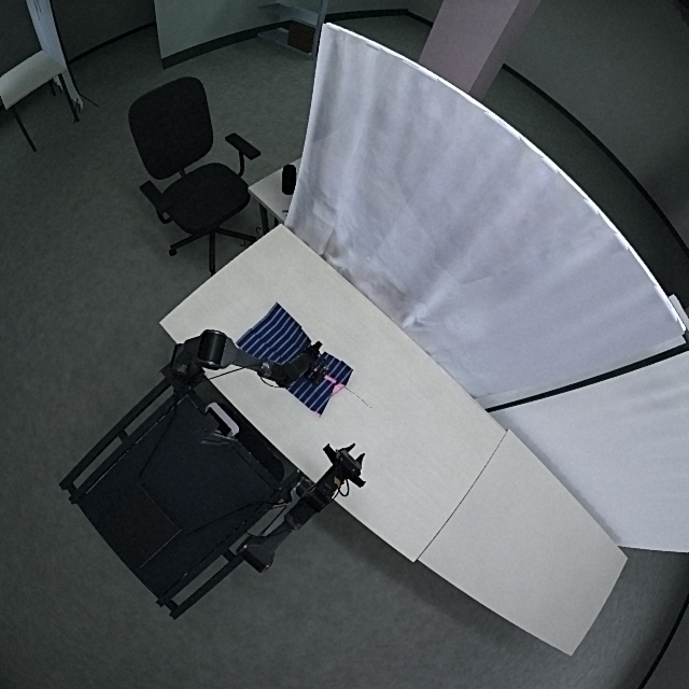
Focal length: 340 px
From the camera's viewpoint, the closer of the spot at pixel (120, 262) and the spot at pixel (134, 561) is the spot at pixel (134, 561).
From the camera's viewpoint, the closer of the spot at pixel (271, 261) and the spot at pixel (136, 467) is the spot at pixel (136, 467).
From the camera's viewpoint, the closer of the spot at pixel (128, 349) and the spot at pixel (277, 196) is the spot at pixel (277, 196).
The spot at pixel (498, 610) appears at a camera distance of 3.6 ft.
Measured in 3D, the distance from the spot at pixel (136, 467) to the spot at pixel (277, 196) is 4.4 ft.
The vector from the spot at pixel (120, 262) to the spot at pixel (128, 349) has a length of 2.2 ft.
